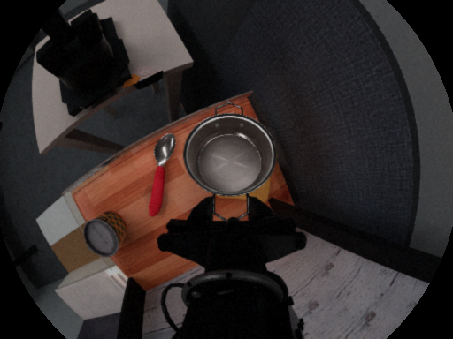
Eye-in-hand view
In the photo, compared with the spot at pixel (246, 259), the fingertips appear higher.
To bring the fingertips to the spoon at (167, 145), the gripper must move 4.2in left, 2.5in up and 4.4in forward.
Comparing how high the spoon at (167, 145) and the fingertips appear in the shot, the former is higher.
